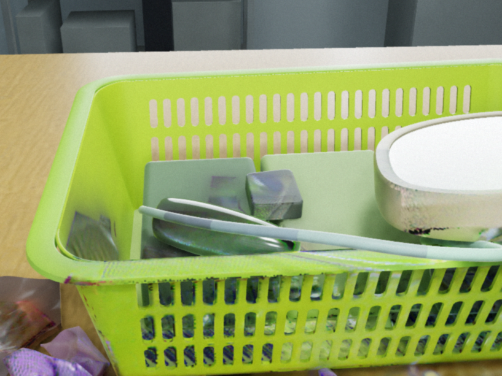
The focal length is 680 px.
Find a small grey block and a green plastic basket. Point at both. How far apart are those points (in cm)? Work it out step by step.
Small grey block: at (276, 200), depth ~ 32.2 cm
Green plastic basket: at (106, 115), depth ~ 38.5 cm
Gap in the image plane ~ 9.9 cm
Depth gap = 38.5 - 32.2 = 6.3 cm
Straight-line distance = sqrt(gap in the image plane**2 + depth gap**2) = sqrt(9.9**2 + 6.3**2) = 11.7 cm
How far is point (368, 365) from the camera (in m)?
0.290
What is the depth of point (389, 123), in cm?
40.2
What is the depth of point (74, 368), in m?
0.263
